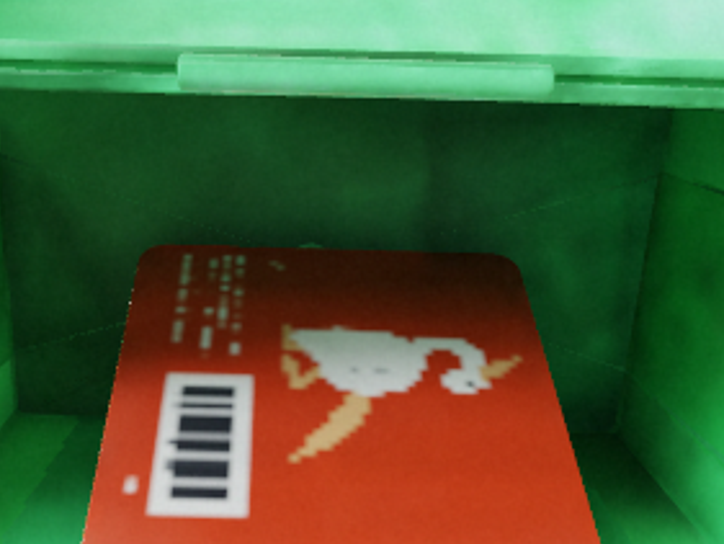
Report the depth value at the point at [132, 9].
5.1 inches
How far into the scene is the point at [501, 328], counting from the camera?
6.1 inches
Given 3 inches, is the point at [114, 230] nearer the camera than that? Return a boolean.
false
